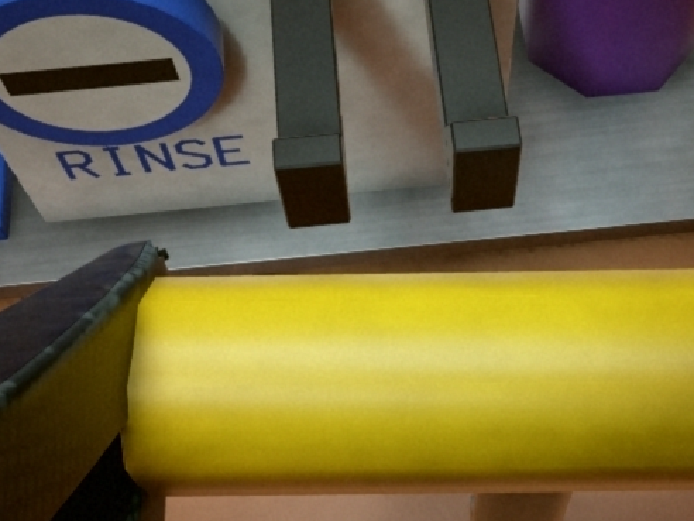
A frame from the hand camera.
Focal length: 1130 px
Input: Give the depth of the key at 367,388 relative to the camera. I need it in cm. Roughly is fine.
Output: approximately 8 centimeters
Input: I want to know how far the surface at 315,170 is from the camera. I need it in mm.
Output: approximately 127 millimeters
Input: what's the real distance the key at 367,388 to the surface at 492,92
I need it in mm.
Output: approximately 65 millimeters
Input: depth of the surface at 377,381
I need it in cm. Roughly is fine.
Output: approximately 8 centimeters
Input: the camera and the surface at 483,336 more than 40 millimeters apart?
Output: yes
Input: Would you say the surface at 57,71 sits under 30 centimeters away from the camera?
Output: yes
